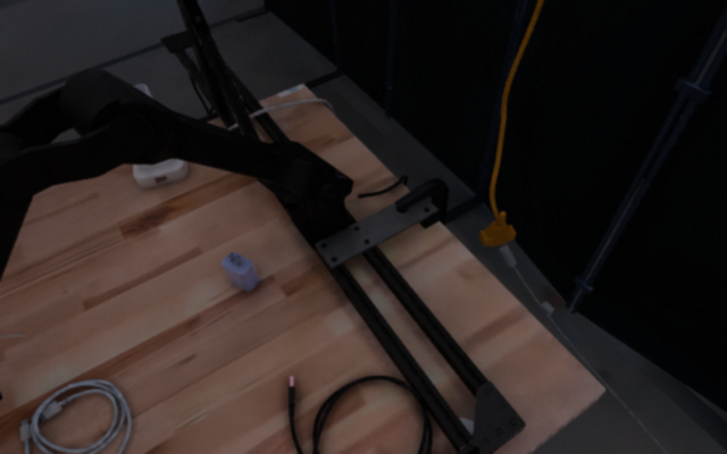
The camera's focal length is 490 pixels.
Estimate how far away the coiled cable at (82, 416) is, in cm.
56.1
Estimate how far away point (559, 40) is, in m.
1.18
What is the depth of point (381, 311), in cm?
66.0
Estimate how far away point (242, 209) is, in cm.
78.9
